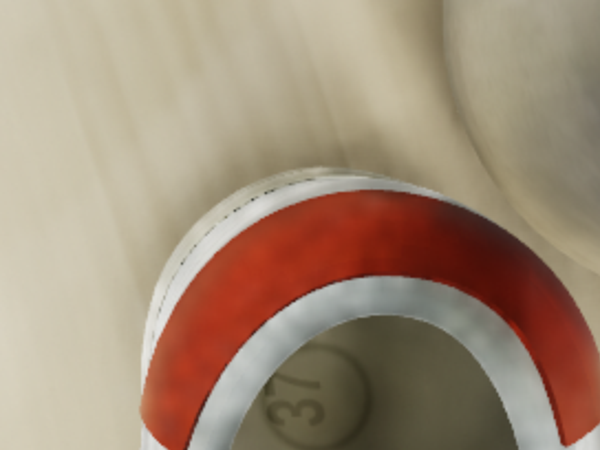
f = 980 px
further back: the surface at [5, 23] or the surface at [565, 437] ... the surface at [5, 23]
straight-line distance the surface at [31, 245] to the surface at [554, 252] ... 0.091 m
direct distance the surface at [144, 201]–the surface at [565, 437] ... 0.084 m
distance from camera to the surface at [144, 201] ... 0.170 m
